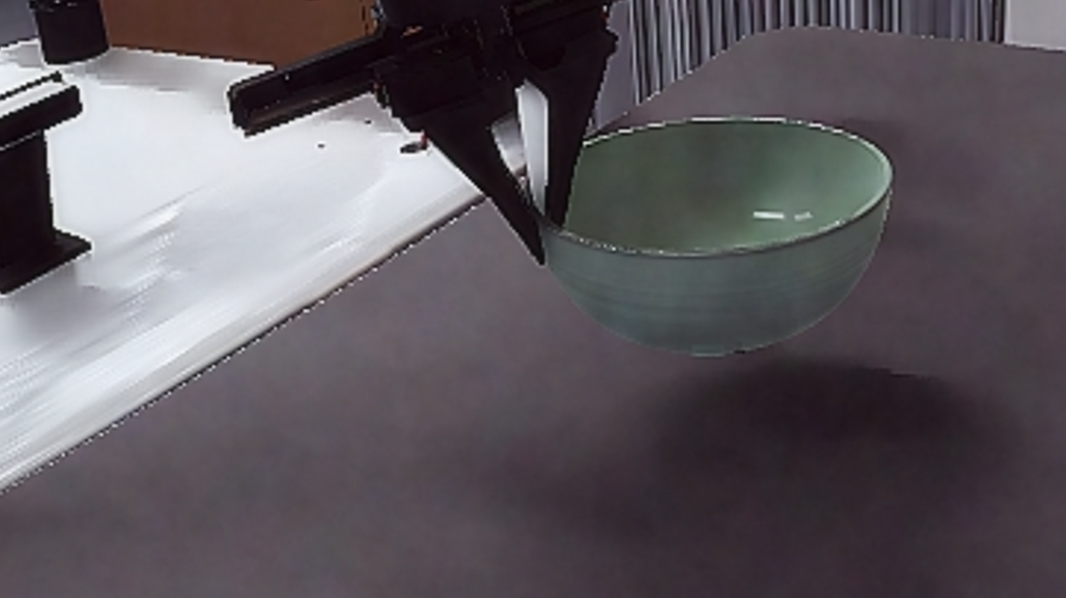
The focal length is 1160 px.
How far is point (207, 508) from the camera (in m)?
0.428
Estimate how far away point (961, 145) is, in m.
0.633
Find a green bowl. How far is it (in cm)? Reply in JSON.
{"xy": [705, 210], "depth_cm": 46.6}
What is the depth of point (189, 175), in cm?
77.3
